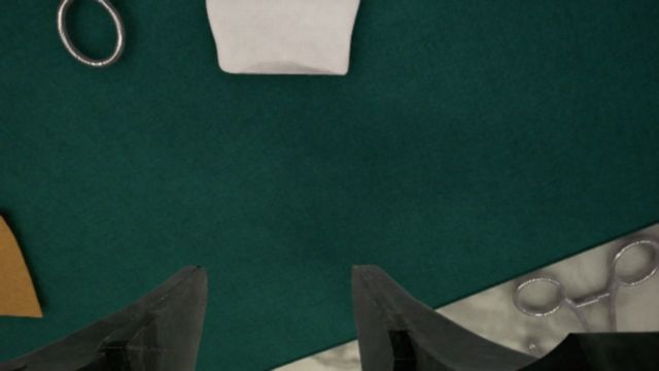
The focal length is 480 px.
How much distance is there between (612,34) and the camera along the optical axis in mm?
171

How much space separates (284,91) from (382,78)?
3.7cm

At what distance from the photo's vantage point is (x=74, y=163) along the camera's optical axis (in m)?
0.193

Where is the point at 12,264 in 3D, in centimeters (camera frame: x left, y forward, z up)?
(14.0, 21.2, -3.5)

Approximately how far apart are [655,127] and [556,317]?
0.103 metres

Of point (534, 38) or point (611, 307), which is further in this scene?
point (611, 307)

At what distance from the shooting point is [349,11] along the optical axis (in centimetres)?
15.9

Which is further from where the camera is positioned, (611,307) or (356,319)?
(611,307)

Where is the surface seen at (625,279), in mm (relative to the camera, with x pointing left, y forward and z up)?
(-140, 227, -45)

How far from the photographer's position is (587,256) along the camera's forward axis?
220 millimetres

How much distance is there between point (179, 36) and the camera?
6.68 inches

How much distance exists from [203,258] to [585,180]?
16.7 centimetres

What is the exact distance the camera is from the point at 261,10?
0.525ft

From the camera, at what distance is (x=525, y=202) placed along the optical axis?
20.3cm

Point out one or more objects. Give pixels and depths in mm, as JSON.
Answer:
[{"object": "silver clamp", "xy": [615, 287], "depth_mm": 222}, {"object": "silver hemostat", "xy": [65, 41], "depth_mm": 164}]

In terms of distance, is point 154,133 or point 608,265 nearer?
point 154,133

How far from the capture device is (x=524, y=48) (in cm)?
17.3

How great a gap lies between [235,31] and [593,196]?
0.521ft
